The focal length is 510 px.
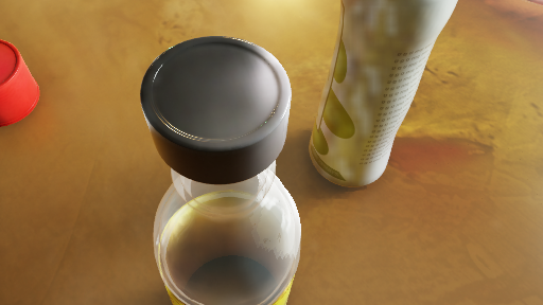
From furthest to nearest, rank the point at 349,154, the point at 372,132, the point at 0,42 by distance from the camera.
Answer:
the point at 0,42, the point at 349,154, the point at 372,132

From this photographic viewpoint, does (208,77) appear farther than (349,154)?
No

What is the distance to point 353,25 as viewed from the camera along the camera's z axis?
0.225m

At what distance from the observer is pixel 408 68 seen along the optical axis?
0.788 feet

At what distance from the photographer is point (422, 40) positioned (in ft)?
0.729

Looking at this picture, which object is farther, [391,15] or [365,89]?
[365,89]

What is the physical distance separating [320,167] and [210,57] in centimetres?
21.4

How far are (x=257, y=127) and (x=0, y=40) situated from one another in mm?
301

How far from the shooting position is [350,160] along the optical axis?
307mm

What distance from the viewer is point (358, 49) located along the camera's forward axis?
233 millimetres

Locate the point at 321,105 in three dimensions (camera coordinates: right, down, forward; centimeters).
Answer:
(2.9, -2.7, 29.6)

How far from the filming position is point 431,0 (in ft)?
0.666

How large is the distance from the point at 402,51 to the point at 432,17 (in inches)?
0.82

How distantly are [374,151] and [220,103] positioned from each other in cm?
19.4

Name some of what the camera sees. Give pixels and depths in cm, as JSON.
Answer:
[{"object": "spray bottle", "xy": [360, 132], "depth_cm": 28.0}]

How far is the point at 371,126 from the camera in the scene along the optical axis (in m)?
0.274

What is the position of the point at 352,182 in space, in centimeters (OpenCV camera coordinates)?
(5.2, 2.0, 32.9)

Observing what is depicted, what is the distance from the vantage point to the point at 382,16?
210mm
